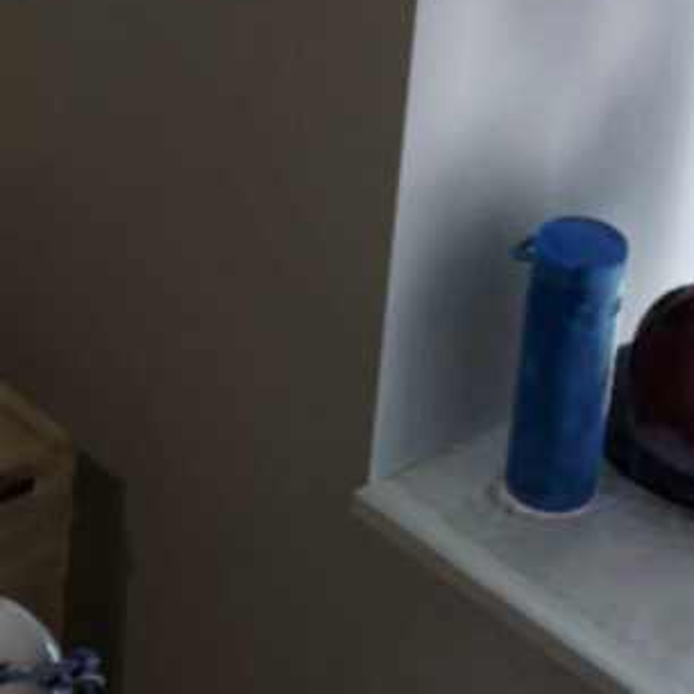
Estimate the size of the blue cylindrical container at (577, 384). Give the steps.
Physical span ≈ 22.9 cm
Opposite edges: (561, 512), (570, 215)
Apparent span = √((570 - 561)² + (512 - 215)²) = 297 px
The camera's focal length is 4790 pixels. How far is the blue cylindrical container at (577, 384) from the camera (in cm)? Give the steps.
Depth = focal length · physical span / apparent span = 4790 · 22.9 / 297 = 369.3 cm
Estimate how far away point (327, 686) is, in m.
3.657
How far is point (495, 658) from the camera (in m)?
3.494
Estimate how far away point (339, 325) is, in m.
3.497
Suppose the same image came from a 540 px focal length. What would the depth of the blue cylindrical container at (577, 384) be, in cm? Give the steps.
Depth = focal length · physical span / apparent span = 540 · 22.9 / 297 = 41.6 cm
